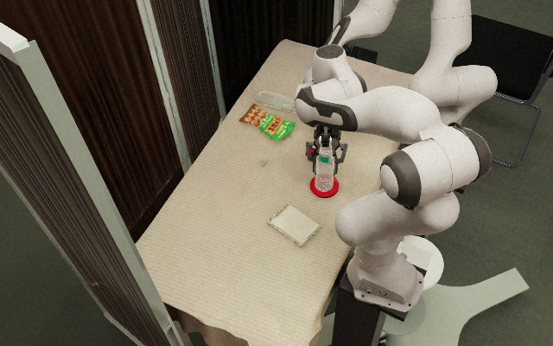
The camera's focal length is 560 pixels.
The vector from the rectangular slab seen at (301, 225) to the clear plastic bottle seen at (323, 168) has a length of 0.6 ft.
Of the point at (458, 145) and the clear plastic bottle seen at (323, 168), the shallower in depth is the point at (458, 145).
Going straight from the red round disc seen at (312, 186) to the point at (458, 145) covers 2.8 ft.
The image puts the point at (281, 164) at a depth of 6.3 ft.
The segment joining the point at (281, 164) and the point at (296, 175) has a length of 0.2 ft.
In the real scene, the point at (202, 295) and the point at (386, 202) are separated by 2.2 ft, point to point.
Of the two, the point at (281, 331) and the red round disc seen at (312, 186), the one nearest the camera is the point at (281, 331).
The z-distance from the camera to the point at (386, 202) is 4.1 ft.
